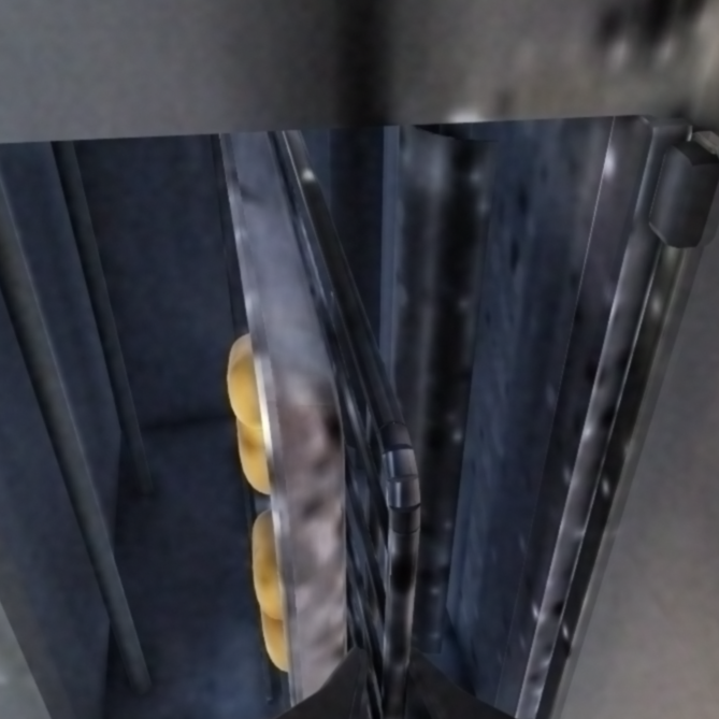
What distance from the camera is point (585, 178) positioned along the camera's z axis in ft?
0.653

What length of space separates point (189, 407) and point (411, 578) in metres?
0.426

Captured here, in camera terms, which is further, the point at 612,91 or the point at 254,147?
the point at 254,147

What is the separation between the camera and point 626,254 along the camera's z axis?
0.173 m

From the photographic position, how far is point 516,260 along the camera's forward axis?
0.252 m

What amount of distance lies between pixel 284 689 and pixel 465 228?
22.4cm

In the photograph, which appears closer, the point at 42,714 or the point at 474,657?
the point at 42,714

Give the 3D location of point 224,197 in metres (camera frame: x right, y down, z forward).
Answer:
(-0.053, -0.064, 0.310)

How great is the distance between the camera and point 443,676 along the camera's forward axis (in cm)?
12.4

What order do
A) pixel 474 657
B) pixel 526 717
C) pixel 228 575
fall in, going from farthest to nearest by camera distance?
pixel 228 575
pixel 474 657
pixel 526 717

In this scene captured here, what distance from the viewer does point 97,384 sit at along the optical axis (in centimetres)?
44.1

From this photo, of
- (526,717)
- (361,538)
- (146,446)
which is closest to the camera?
(361,538)

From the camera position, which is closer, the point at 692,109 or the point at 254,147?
the point at 692,109

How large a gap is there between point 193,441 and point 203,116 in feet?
1.243

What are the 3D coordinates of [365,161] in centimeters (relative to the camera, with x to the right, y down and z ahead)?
(0.3, -8.7, 34.6)

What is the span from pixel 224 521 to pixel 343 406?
0.317 ft

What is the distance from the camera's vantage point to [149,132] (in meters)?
0.147

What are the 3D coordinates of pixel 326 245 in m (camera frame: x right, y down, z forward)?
(-0.006, -0.019, 0.133)

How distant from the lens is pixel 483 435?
308 millimetres

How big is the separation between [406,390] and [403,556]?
16.8 cm

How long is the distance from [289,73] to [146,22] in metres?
0.026

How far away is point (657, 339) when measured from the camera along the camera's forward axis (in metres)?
0.179

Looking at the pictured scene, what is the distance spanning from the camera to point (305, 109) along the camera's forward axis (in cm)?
14.8
